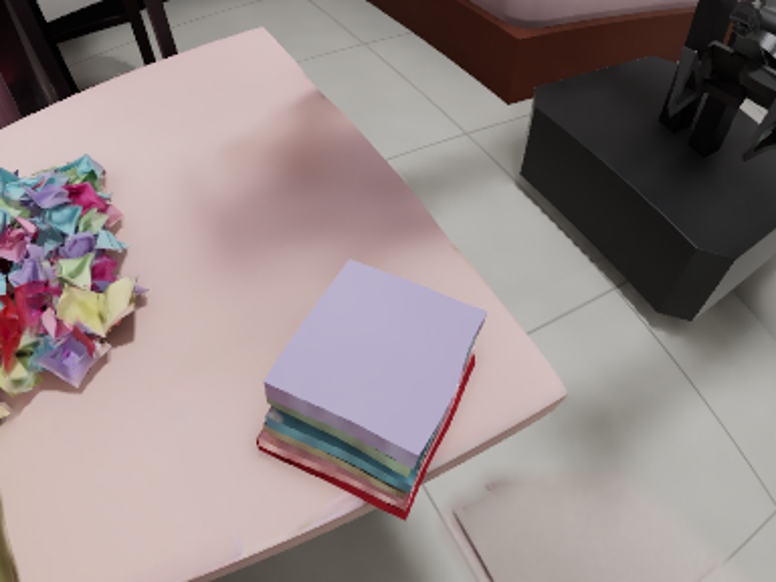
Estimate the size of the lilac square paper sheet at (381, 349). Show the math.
True size ≈ 13.2 cm
Edge pixels: (309, 315), (456, 385)
Size in the image = sqrt((456 - 309)^2 + (385 - 315)^2) = 163 px
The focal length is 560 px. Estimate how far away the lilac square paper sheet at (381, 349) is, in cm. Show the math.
Depth = focal length * true size / size in the image = 560 * 13.2 / 163 = 45.3 cm
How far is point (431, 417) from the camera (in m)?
0.408
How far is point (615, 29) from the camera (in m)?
1.448
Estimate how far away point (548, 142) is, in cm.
114.1
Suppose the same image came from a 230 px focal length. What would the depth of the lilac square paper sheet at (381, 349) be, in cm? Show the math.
Depth = focal length * true size / size in the image = 230 * 13.2 / 163 = 18.6 cm
